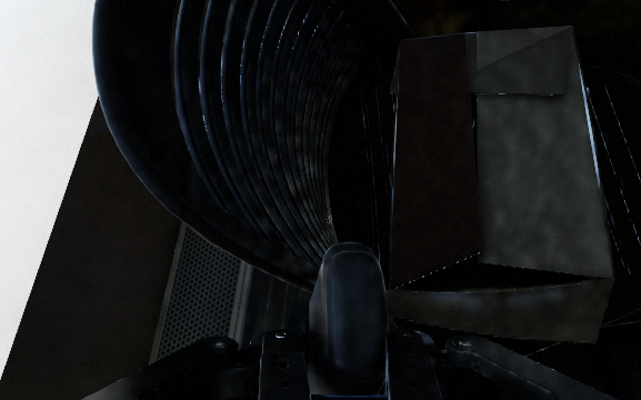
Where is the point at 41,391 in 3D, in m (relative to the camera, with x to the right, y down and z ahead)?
(-0.233, 0.160, 0.367)

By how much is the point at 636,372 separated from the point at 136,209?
975mm

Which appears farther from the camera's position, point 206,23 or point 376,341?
point 206,23

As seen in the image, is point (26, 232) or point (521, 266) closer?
point (26, 232)

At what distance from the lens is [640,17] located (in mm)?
735

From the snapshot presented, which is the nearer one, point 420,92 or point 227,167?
point 227,167

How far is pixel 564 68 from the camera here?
0.513m

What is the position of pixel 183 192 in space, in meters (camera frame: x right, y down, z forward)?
(-0.077, -0.004, 0.246)

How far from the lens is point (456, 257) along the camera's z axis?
0.460m

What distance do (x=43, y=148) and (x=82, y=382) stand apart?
0.225m

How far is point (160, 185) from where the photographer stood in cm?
23.8

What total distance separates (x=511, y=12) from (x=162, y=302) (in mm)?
740

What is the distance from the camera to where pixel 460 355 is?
0.127 m

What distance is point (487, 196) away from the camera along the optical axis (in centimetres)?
48.6

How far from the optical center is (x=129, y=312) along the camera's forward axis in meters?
0.472

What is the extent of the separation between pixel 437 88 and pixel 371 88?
0.677 ft

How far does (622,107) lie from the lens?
2.043 feet
